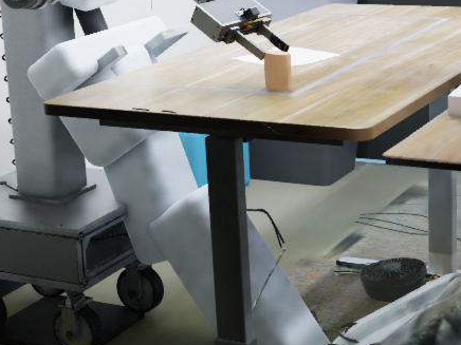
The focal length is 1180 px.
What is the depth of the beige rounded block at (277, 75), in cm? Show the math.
Real size: about 8.4 cm
Endpoints: (277, 50), (277, 90)
Size in pixels = 90 - 50 = 40 px
Distance = focal length * real size / size in pixels = 1180 * 8.4 / 40 = 247.8 cm
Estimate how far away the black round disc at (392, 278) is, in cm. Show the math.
Real size: about 19.7 cm
Endpoints: (363, 286), (426, 271)
Size in pixels = sqrt((426 - 363)^2 + (286 - 271)^2) = 65 px
Distance = focal length * real size / size in pixels = 1180 * 19.7 / 65 = 357.6 cm
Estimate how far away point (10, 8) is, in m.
3.214
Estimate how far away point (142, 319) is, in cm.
354.9
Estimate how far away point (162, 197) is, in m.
3.212
